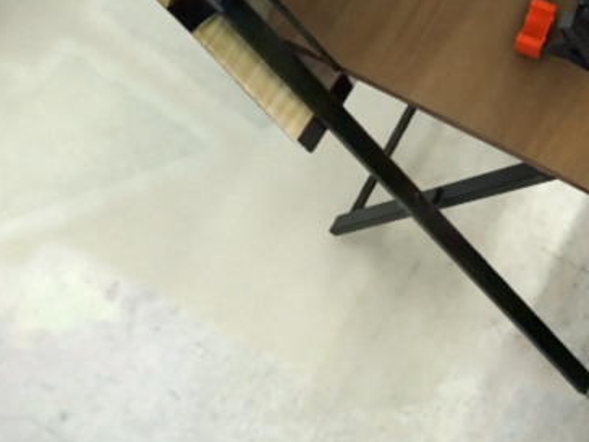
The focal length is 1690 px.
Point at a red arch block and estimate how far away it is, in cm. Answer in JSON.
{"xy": [529, 41], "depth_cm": 196.3}
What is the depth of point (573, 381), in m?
2.469
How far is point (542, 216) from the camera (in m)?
2.634
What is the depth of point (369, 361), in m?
2.521
